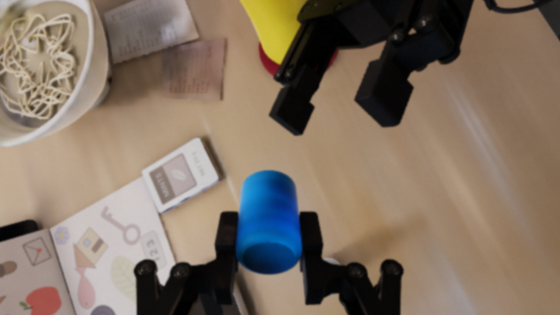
camera-to-pink paper slip located at column 199, row 72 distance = 40.5cm
the small white box located at column 186, row 178 distance to camera = 38.4cm
the white paper slip located at column 139, row 30 → point column 278, row 113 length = 36.0cm
